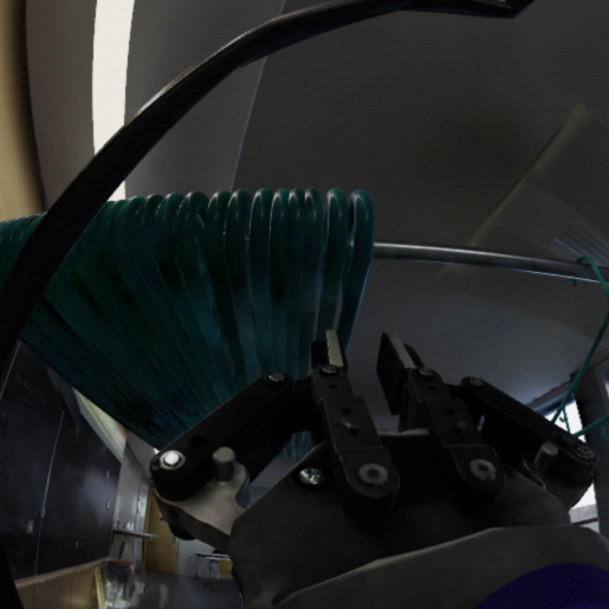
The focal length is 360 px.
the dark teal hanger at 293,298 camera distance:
6.8 in
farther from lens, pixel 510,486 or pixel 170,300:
pixel 170,300
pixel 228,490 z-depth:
3.1 in
